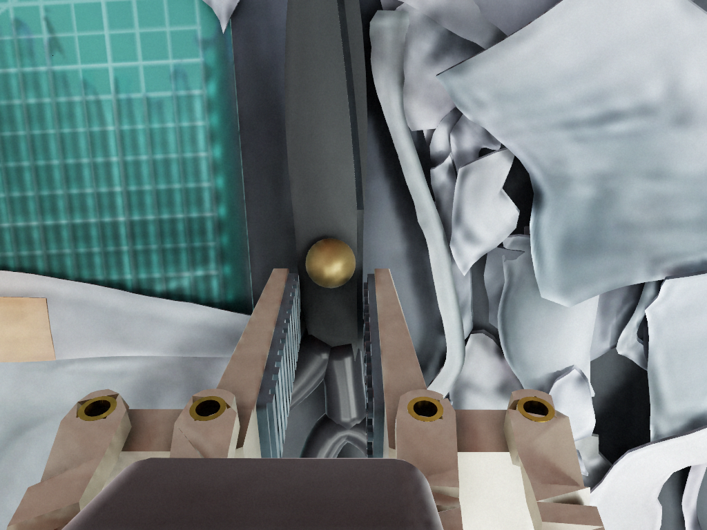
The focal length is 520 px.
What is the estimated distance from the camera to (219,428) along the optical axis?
0.269 feet

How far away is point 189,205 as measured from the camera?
0.176 metres

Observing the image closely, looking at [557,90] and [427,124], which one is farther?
[427,124]

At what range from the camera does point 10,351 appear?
7.15 inches

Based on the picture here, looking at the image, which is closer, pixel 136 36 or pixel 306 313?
pixel 306 313

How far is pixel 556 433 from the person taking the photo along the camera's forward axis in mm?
82

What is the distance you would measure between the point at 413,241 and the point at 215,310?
0.236ft

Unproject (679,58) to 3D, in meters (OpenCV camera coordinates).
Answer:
(0.068, -0.043, 0.108)

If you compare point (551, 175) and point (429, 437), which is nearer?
point (429, 437)

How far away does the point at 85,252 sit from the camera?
17.9cm

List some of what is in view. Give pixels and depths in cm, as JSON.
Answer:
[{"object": "pale fabric scrap", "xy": [391, 54], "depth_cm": 16.0}]

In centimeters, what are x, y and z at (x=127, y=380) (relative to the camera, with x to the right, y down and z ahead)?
(-8.0, 4.1, 18.3)

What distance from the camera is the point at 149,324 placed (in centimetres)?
18.0

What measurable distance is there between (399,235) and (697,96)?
0.308 ft

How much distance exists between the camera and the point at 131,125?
0.566 feet

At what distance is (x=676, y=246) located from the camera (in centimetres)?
13.6

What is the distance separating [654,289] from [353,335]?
8.9cm

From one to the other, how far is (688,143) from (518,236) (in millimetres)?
55
